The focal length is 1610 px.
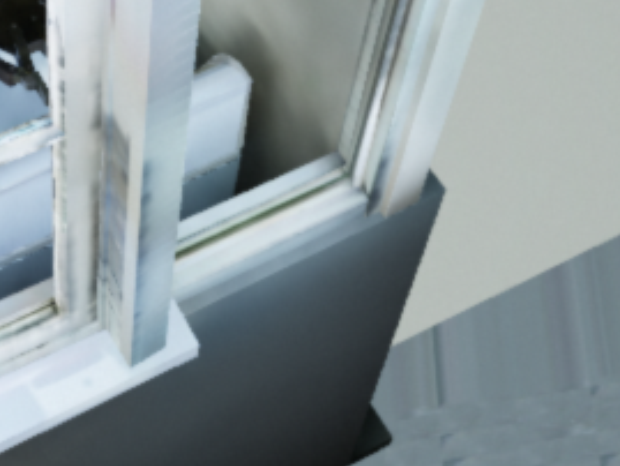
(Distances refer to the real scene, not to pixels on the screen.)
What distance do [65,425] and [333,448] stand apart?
0.917m

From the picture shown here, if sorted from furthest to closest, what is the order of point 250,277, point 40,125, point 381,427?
point 381,427 > point 250,277 > point 40,125

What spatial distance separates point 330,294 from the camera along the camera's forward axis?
8.160 ft

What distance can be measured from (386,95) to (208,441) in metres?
0.826

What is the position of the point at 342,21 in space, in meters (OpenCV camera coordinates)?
(0.045, -0.290, 2.221)

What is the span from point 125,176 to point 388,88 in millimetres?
468

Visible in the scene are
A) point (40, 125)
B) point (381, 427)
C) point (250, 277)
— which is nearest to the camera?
point (40, 125)

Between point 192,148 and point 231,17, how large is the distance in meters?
0.234

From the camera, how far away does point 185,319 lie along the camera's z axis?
88.94 inches

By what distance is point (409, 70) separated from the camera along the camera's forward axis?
2.072m

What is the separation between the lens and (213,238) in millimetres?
2248

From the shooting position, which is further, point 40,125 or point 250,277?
point 250,277

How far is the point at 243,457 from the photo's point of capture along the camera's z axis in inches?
113.59

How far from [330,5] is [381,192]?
0.927ft

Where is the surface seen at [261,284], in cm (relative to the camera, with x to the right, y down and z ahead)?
(-6.9, 7.4, 231.0)

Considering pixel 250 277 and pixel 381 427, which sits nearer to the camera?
pixel 250 277

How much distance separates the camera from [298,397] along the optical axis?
2791mm

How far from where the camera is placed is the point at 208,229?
88.77 inches

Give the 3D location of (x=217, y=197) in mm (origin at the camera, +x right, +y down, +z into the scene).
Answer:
(-152, -59, 2653)

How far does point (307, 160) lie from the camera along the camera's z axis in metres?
2.529

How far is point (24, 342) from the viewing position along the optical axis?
211.6cm

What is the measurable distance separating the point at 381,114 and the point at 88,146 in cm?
51.2
